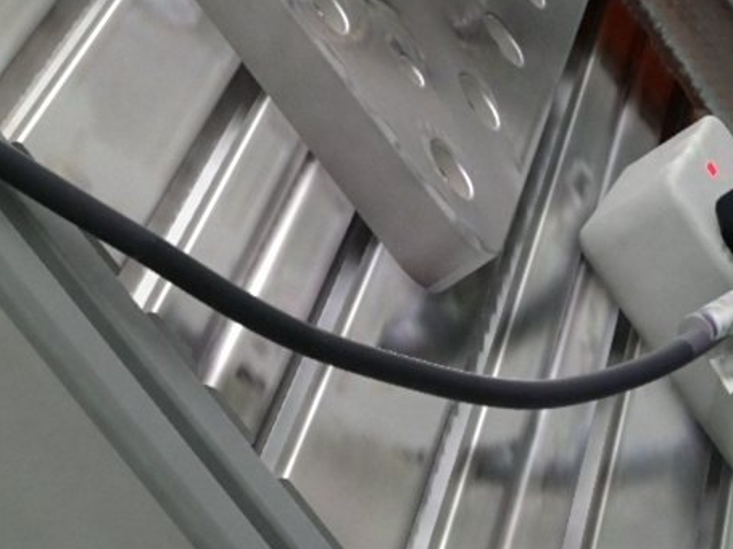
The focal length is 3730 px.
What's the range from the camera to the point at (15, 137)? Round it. 67 cm
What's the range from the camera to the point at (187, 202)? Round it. 75 cm
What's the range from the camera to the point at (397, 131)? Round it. 79 cm
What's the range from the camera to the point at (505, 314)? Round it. 84 cm
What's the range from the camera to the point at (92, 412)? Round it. 64 cm
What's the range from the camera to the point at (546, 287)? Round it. 87 cm
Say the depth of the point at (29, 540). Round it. 66 cm
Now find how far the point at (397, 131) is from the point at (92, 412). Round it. 17 cm
